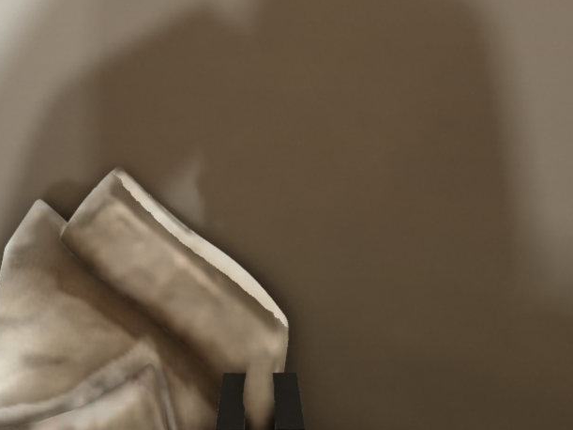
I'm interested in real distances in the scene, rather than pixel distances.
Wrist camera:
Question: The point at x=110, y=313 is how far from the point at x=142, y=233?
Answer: 3.8 cm

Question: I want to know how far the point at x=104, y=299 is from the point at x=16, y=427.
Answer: 5.1 cm

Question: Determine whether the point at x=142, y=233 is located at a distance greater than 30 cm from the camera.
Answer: no

